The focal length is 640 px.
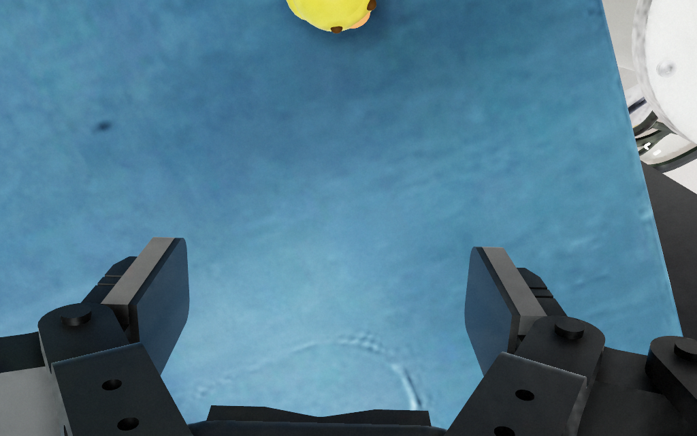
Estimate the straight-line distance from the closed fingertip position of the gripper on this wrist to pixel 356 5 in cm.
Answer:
11.5

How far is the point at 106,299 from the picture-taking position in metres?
0.118

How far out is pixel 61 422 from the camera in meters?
0.088

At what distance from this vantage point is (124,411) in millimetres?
77

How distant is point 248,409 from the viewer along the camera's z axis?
0.295 ft

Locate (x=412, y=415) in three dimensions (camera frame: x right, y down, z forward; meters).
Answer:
(0.009, 0.028, 0.090)

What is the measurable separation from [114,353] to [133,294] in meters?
0.031

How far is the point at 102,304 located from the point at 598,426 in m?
0.090

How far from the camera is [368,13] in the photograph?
235mm

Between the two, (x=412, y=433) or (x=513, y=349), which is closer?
(x=412, y=433)

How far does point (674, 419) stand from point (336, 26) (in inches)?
6.89

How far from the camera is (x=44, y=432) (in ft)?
0.352

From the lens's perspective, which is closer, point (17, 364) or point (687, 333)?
point (17, 364)

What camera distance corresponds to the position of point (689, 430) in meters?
0.103

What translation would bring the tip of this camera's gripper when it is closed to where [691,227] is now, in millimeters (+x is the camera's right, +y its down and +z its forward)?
(326, -6, 441)

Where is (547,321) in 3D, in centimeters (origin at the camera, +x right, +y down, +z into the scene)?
(3.5, 1.8, 11.3)

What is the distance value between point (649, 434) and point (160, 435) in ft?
0.258

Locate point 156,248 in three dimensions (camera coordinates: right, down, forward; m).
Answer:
(-0.043, 0.007, 0.141)

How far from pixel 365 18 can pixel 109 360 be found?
17.9 cm

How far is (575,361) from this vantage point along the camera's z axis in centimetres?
10.1

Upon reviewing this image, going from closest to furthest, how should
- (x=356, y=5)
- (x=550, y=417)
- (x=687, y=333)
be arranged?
(x=550, y=417), (x=356, y=5), (x=687, y=333)

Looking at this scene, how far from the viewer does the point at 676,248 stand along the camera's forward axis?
0.569 m

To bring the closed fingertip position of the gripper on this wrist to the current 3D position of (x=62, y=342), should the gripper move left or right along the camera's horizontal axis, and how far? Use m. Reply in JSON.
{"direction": "left", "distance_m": 0.041}

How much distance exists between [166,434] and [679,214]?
0.654 meters

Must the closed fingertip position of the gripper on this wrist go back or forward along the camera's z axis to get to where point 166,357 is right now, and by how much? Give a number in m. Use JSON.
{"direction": "back", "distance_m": 0.018}

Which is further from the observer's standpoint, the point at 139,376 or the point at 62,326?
the point at 62,326

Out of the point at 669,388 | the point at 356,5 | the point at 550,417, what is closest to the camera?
the point at 550,417
